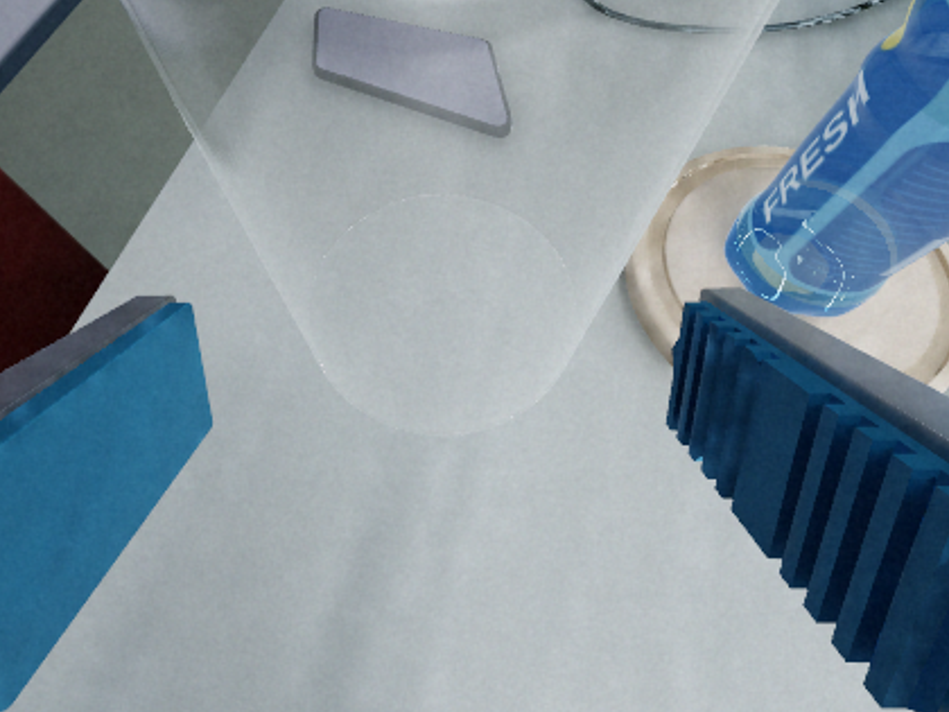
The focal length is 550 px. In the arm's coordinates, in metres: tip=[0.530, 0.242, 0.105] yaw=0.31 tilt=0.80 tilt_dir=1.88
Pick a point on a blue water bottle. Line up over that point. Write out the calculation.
Blue water bottle: pixel (941, 105)
Where the gripper would land: (437, 509)
Error right in the picture ~ 0.153 m
Error up in the picture ~ 0.101 m
Picture right, in the arm's axes = (cos(yaw), sin(yaw)) = (cos(0.31), sin(0.31)) = (0.952, 0.305)
Picture up, in the arm's axes = (-sin(yaw), cos(yaw)) = (-0.305, 0.952)
Move = error right * picture right + error up * picture up = 0.153 * (0.952, 0.305) + 0.101 * (-0.305, 0.952) = (0.115, 0.143) m
Target = tip + move = (0.530, 0.242) + (0.115, 0.143) = (0.645, 0.385) m
Length of the move = sqrt(0.115**2 + 0.143**2) = 0.184 m
Lined up already (within 0.02 m)? 0.184 >= 0.02, so no
